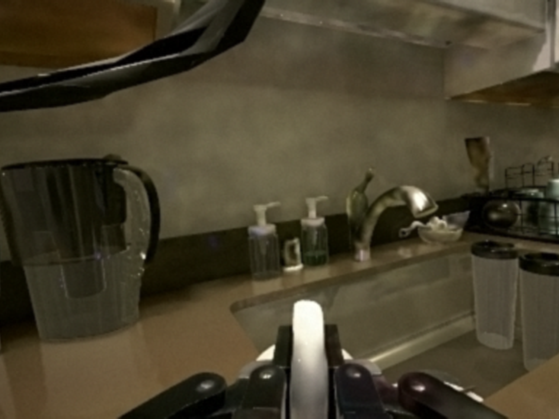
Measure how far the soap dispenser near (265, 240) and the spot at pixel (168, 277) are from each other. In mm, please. 219 mm
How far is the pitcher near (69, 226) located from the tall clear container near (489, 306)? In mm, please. 844 mm
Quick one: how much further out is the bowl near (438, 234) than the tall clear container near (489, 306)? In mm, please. 128 mm
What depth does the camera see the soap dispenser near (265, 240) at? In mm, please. 656 mm
